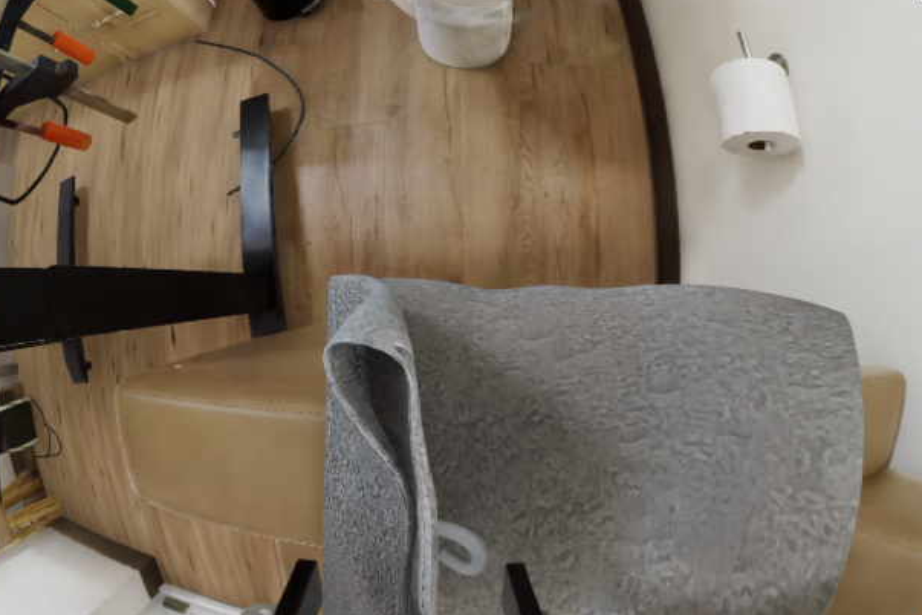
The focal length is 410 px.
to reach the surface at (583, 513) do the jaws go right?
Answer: yes
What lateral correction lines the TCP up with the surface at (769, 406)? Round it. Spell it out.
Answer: seven inches right
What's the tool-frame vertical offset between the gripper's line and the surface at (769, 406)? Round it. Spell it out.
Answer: two inches up
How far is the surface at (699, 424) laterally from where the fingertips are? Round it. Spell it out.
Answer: six inches right
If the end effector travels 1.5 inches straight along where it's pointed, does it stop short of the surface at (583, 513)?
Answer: yes
